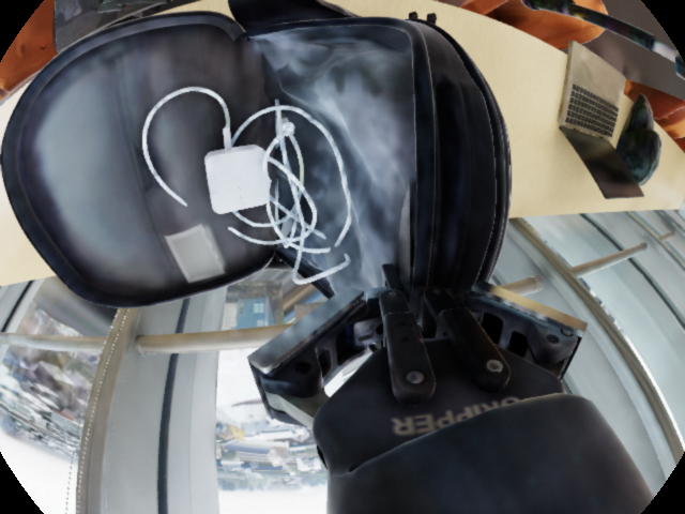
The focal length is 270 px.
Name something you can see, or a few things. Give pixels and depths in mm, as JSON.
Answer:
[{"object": "white charger adapter", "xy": [240, 178], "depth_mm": 221}, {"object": "white charging cable", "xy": [290, 127], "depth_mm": 196}, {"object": "laptop", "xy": [583, 105], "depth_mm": 413}]

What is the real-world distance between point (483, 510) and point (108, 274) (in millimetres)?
317

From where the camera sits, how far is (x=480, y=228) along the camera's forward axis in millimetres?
114

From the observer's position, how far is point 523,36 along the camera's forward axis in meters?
0.322

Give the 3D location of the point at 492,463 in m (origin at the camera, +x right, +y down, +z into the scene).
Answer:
(0.022, 0.030, 0.027)

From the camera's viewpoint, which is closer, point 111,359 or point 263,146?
point 263,146

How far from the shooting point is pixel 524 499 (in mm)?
20

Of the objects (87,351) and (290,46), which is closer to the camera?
(290,46)

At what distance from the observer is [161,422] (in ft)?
1.331

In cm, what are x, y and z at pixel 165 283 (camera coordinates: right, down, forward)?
(-18.7, 2.8, 24.4)

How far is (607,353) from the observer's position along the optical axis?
13.30 inches

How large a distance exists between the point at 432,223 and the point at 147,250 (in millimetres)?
260

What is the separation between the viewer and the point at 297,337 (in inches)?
3.41

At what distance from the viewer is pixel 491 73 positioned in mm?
376

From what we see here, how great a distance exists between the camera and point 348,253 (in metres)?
0.233

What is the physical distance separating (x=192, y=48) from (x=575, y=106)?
76.6 cm

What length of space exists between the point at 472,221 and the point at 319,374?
0.295 feet

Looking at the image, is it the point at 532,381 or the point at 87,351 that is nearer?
the point at 532,381
